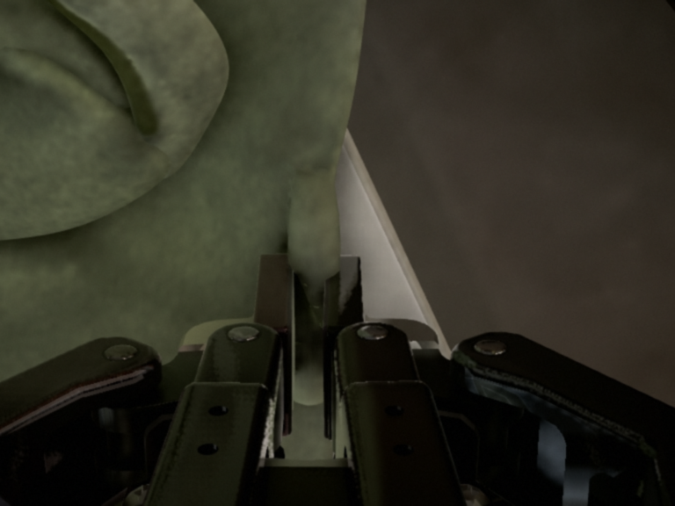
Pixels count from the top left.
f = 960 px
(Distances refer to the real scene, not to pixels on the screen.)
Pixel [648, 282] lies at a distance from pixel [625, 371] of about 0.10 m.
Pixel [214, 406] lies at roughly 0.12 m from the camera.
Pixel [391, 397] lies at roughly 0.13 m from the camera.
